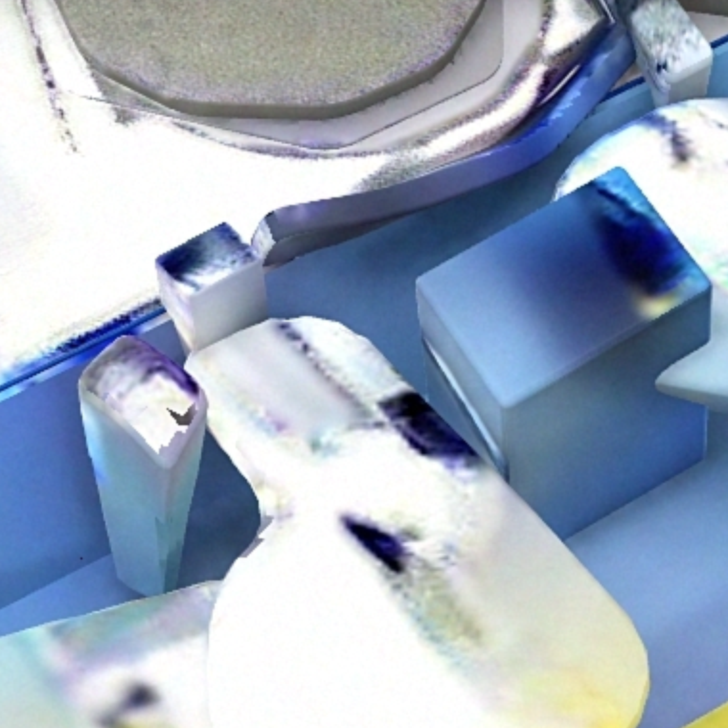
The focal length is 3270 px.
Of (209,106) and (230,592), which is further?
(209,106)

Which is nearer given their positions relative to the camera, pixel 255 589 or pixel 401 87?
pixel 255 589

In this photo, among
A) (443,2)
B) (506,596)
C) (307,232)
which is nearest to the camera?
(506,596)

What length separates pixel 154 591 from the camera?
1.28 meters

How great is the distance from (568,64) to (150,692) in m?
0.35

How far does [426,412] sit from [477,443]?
28mm

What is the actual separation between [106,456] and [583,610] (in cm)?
19.2

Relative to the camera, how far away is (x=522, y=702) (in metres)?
1.17

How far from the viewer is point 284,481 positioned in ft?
4.07

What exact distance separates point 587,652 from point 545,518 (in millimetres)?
130

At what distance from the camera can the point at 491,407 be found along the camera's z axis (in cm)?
122.6

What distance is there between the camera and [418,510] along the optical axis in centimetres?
122.4

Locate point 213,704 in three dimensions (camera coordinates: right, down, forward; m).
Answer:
(-0.054, 0.122, 1.171)

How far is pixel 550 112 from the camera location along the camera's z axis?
1.33 meters

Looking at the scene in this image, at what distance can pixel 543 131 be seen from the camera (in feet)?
4.35

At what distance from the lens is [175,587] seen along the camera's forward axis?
1296 millimetres

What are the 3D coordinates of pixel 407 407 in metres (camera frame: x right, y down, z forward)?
(0.017, 0.017, 1.260)
